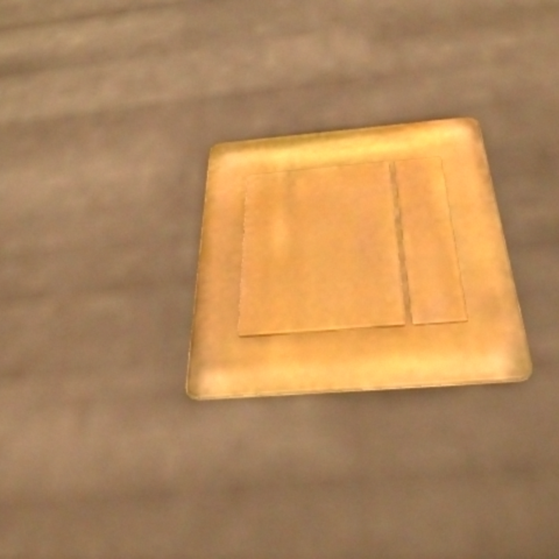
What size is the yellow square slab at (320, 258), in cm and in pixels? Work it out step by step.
Real span ~ 12.1 cm
Endpoints: (198, 266), (506, 248)
Span in the image = sqrt((506 - 198)**2 + (266 - 248)**2) = 309 px
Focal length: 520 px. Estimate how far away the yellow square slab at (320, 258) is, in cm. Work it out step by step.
Depth = focal length * real span / span in the image = 520 * 12.1 / 309 = 20.4 cm
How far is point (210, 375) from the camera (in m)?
0.187
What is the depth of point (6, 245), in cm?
23.0
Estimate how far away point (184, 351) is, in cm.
19.6
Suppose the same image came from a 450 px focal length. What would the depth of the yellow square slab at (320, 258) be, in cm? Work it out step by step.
Depth = focal length * real span / span in the image = 450 * 12.1 / 309 = 17.6 cm
